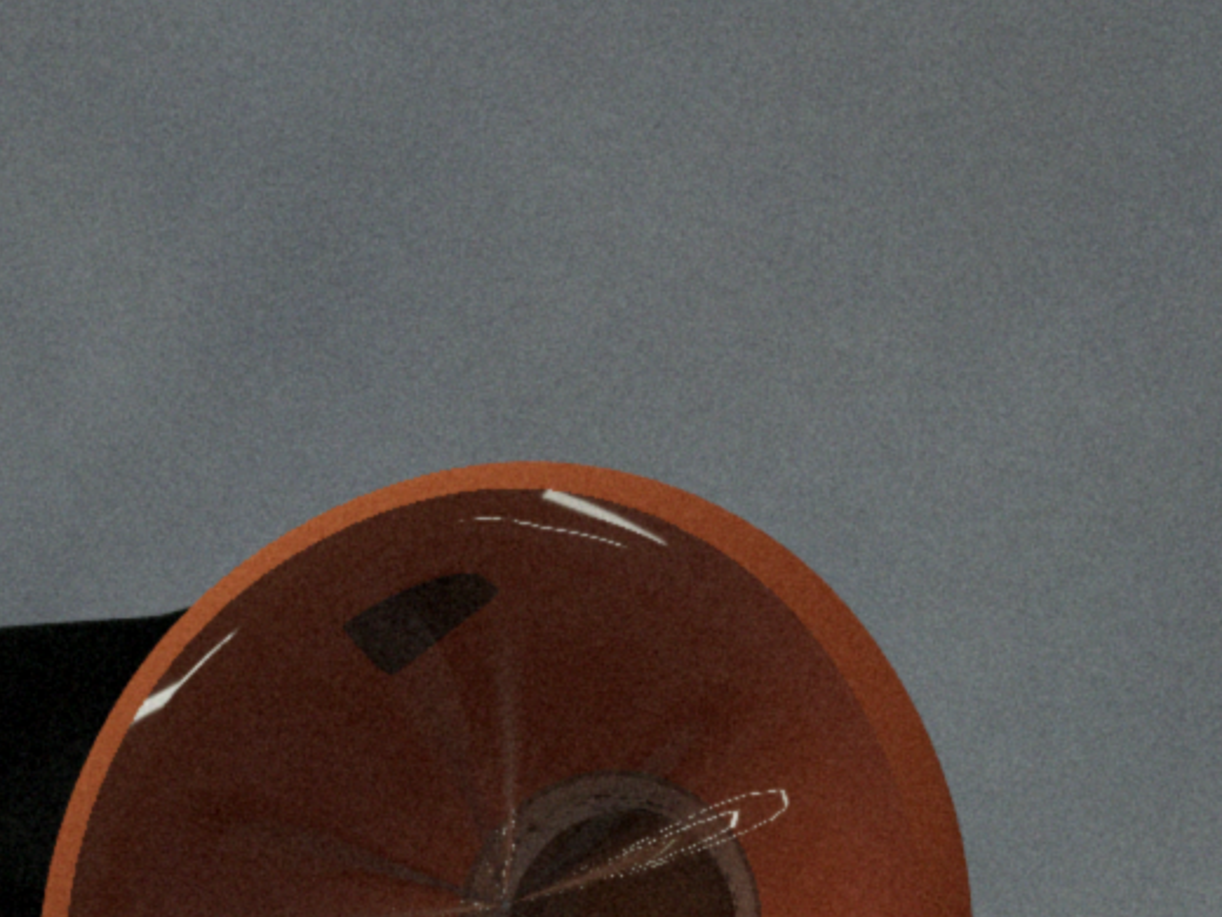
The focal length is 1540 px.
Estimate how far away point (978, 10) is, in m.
0.515
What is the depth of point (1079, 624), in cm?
54.8
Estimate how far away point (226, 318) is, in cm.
66.9
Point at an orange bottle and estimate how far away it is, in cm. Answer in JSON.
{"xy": [475, 892], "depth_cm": 10.5}
